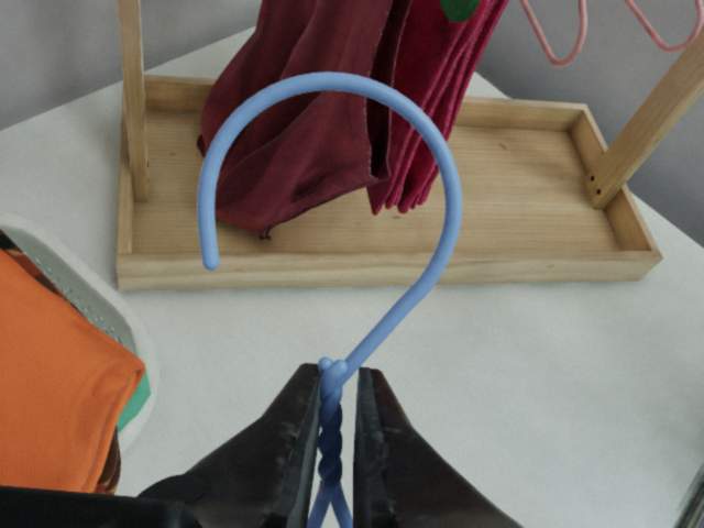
> What's the camera-distance offset of the pink hanger at (537, 29) beyond the blue hanger at (329, 440) (cm)? Leave out the unit.
19.8
> What's the camera-distance offset of the point at (700, 250) beyond the point at (168, 169) (cm)? Leave out the unit.
12.1
> What's the camera-distance offset of the point at (674, 234) beyond the point at (506, 345) (cm)? Leave out the unit.
14.7
